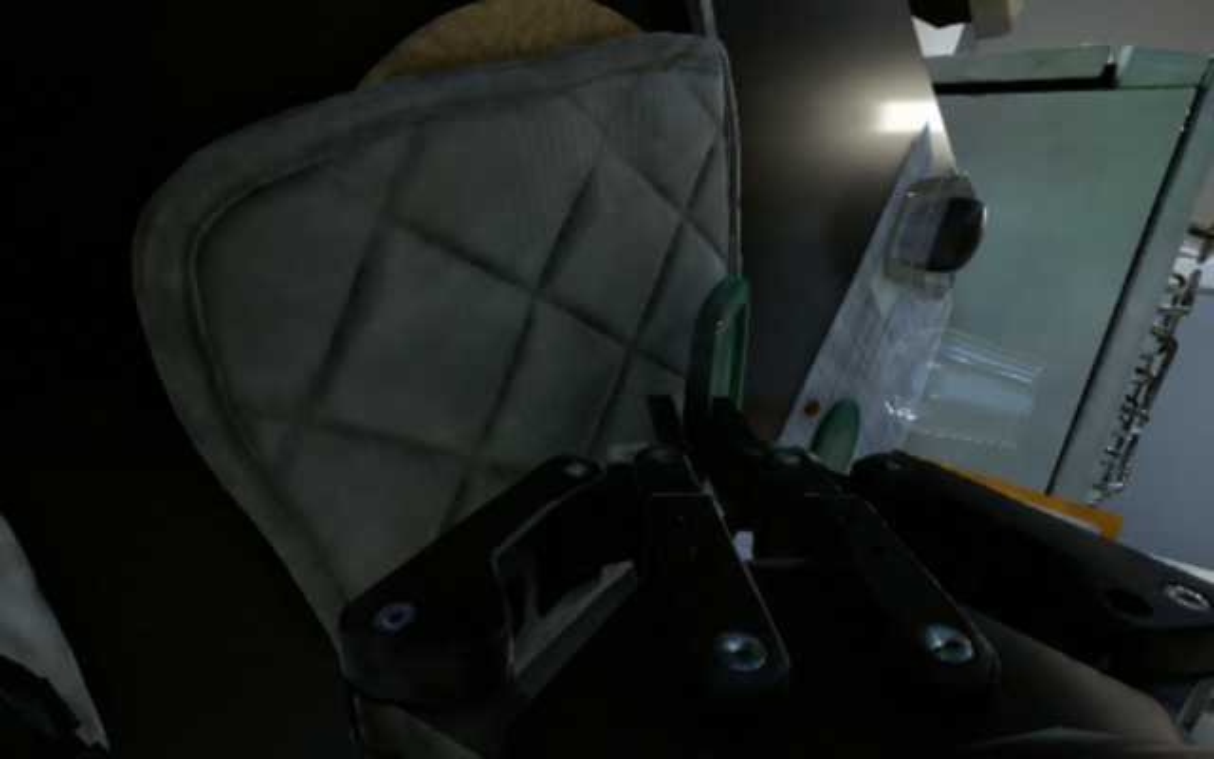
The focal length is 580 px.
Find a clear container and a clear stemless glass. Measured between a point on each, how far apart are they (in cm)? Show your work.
Clear container: at (920, 240), depth ≈ 40.9 cm
Clear stemless glass: at (915, 380), depth ≈ 46.3 cm
Difference across the image ≈ 10.1 cm
Depth difference = 46.3 - 40.9 = 5.4 cm
Total distance = √(difference across the image² + depth difference²) = √(10.1² + 5.4²) = 11.5 cm
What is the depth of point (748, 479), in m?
0.14
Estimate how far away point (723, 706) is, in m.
0.07
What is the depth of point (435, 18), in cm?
14.9
